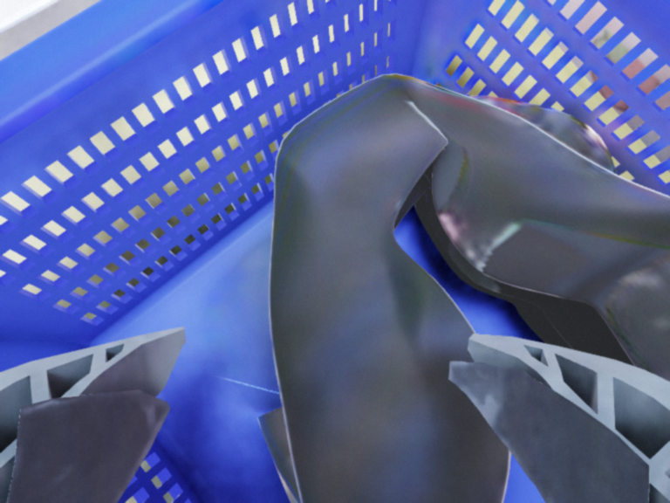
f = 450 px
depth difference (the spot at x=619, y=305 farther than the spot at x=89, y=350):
40 mm
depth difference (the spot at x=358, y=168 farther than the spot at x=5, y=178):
38 mm
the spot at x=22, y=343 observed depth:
163 mm
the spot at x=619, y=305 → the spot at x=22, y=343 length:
205 mm
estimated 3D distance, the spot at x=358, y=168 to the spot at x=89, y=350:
100 mm
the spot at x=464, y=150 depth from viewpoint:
170 mm
